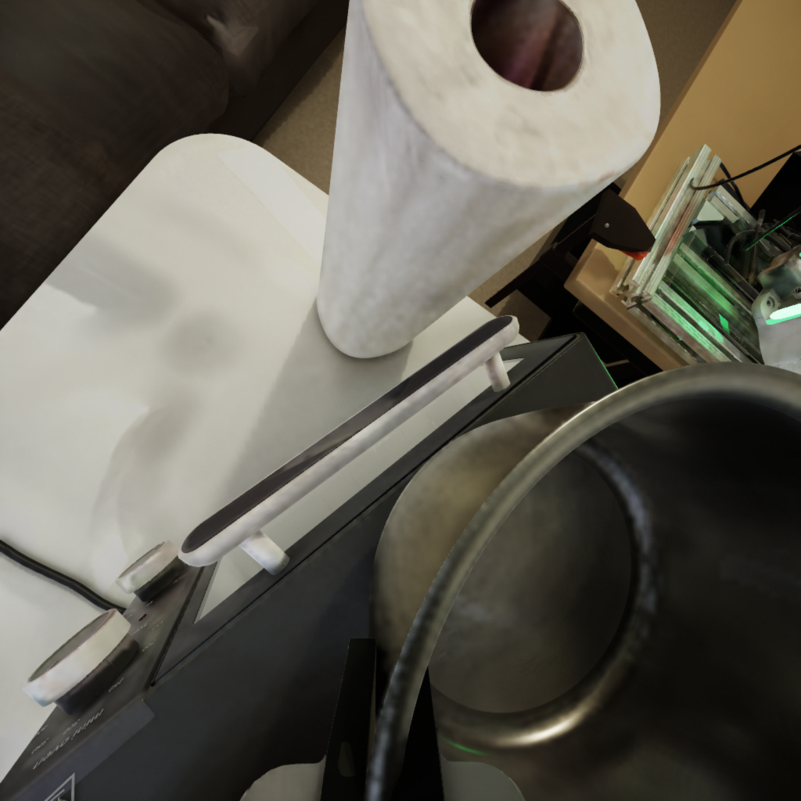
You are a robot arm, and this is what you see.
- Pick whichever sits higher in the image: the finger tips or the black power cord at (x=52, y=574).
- The black power cord at (x=52, y=574) is higher in the image.
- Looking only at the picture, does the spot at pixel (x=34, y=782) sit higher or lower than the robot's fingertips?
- In the picture, the spot at pixel (x=34, y=782) appears lower than the robot's fingertips.
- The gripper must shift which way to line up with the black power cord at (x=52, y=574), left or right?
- Left for the black power cord at (x=52, y=574).
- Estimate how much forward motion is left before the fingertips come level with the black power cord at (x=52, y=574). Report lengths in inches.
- Roughly 8.1 inches.
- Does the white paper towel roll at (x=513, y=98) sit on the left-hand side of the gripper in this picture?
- no
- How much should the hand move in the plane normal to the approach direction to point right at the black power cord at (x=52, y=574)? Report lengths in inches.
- The gripper should go 11.5 inches left and 2.7 inches down.
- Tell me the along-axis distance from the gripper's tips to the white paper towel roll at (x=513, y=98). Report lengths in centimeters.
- 2.0 centimeters ahead.
